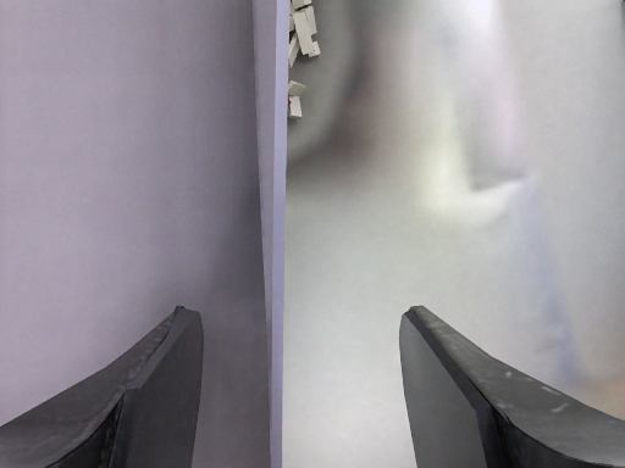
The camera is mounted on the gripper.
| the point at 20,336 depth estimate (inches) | 6.2 |
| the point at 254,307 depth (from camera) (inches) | 6.3 |
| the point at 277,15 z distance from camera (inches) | 3.2 |
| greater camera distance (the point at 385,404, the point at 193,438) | point at 385,404 |
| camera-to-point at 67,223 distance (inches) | 5.9 |
